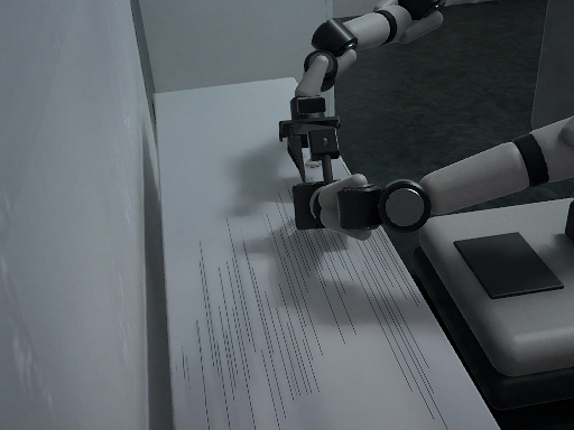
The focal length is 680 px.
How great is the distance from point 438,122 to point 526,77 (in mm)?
581

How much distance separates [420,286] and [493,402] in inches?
17.35

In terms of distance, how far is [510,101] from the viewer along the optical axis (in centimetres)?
257.0

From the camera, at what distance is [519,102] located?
255.6cm

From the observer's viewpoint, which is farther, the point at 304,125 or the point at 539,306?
the point at 539,306

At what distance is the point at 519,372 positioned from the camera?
3.968ft

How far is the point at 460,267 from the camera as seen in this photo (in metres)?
1.396

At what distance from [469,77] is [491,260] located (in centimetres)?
159.3

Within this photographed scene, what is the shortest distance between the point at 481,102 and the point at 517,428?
5.183 feet

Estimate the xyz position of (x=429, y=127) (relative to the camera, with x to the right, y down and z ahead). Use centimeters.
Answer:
(50.8, -31.3, 241.7)

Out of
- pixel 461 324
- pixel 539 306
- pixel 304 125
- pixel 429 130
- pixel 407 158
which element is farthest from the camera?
pixel 429 130

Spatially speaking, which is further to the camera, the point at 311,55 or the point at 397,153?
the point at 397,153

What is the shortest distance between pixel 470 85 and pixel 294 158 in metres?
1.793

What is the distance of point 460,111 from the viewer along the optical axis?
8.261 ft

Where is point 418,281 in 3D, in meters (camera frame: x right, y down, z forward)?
(0.322, 0.163, 1.661)

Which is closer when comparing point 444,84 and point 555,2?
point 555,2

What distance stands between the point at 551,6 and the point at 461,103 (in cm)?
141.8

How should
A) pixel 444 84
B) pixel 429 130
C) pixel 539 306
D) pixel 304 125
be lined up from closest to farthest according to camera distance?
pixel 304 125, pixel 539 306, pixel 429 130, pixel 444 84

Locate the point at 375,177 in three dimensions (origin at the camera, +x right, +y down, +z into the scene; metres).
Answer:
(0.275, -0.117, 2.124)

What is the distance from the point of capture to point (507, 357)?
1200 millimetres

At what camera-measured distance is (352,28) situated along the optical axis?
3.896 feet

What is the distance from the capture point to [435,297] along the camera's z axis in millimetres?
1486

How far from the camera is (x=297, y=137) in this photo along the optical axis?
110.0cm
